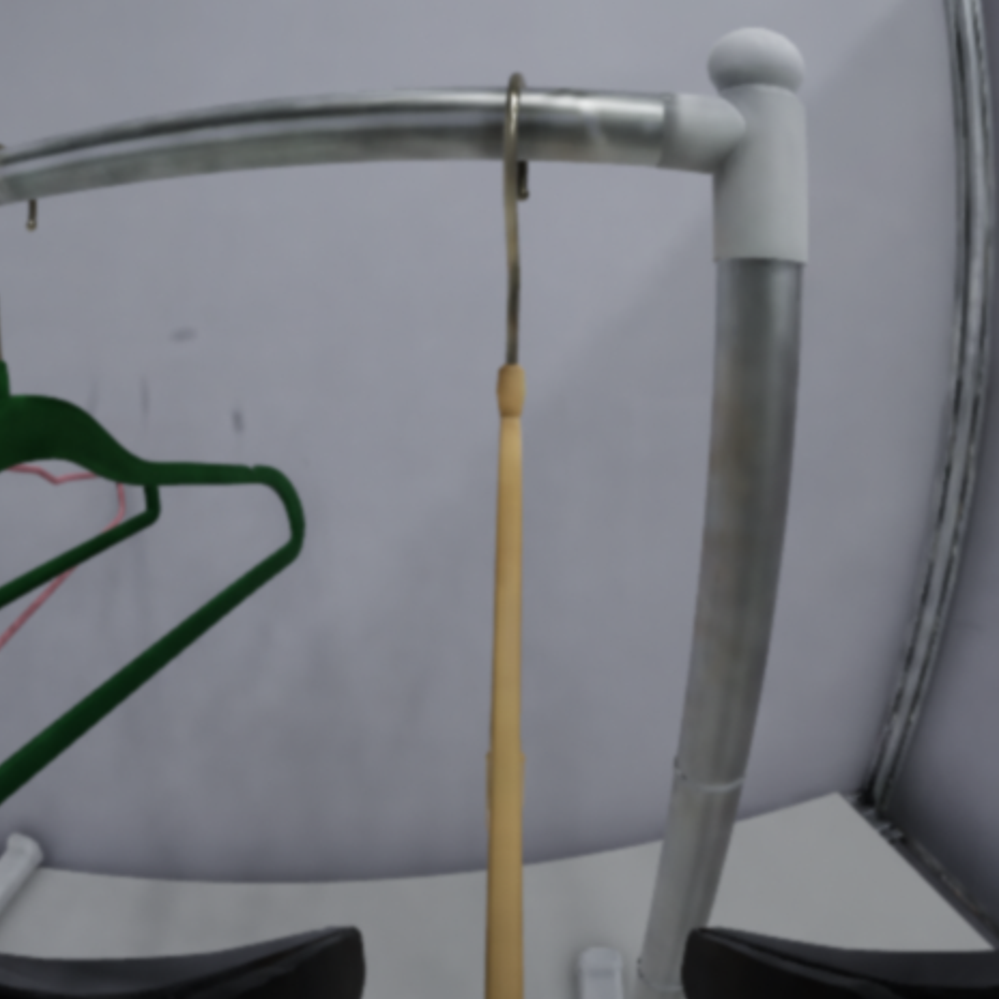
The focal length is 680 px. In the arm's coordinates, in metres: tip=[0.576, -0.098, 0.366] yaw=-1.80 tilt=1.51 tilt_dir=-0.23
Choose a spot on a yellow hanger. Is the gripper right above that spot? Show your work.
Yellow hanger: at (505, 643)
Going straight down, the gripper lands: below the picture
Gap right in the picture: about -0.004 m
Gap up in the picture: about 0.042 m
Picture right, in the arm's axes = (cos(yaw), sin(yaw)) = (cos(-1.80), sin(-1.80)) = (-0.227, -0.974)
Picture up, in the arm's axes = (-sin(yaw), cos(yaw)) = (0.974, -0.227)
Move = gap right * picture right + gap up * picture up = -0.004 * (-0.227, -0.974) + 0.042 * (0.974, -0.227) = (0.042, -0.006) m
Target = tip + move = (0.576, -0.098) + (0.042, -0.006) = (0.618, -0.104) m
Length of the move = sqrt(0.042^2 + (-0.006)^2) = 0.042 m
Lined up (within 0.02 m)? 0.042 >= 0.02, so no
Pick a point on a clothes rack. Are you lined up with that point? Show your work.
Clothes rack: at (641, 132)
Going straight down, the gripper lands: below the picture
Gap right in the picture: about 0.025 m
Gap up in the picture: about 0.091 m
Picture right, in the arm's axes = (cos(yaw), sin(yaw)) = (cos(-1.80), sin(-1.80)) = (-0.227, -0.974)
Picture up, in the arm's axes = (-sin(yaw), cos(yaw)) = (0.974, -0.227)
Move = gap right * picture right + gap up * picture up = 0.025 * (-0.227, -0.974) + 0.091 * (0.974, -0.227) = (0.083, -0.045) m
Target = tip + move = (0.576, -0.098) + (0.083, -0.045) = (0.659, -0.143) m
Length of the move = sqrt(0.083^2 + (-0.045)^2) = 0.094 m
Lined up (within 0.02 m)? 0.094 >= 0.02, so no
